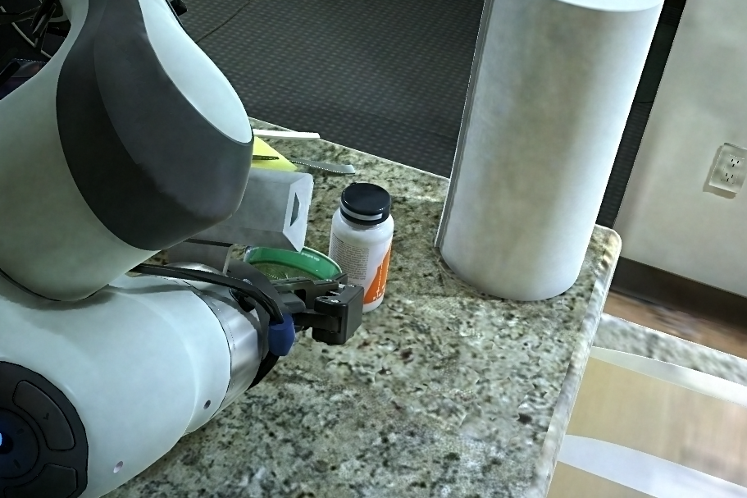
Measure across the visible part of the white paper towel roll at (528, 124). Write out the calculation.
True size: about 13.1 cm
Edges: (463, 111), (619, 143)
Apparent size = sqrt((619 - 463)^2 + (143 - 111)^2) = 159 px
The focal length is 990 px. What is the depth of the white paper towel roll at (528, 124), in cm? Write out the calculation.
Distance = focal length * true size / apparent size = 990 * 13.1 / 159 = 81.6 cm
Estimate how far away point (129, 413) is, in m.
0.41
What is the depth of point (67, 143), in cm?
40.1
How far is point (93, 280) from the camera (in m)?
0.45
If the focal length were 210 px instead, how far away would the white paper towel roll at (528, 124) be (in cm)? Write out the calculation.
Distance = focal length * true size / apparent size = 210 * 13.1 / 159 = 17.3 cm
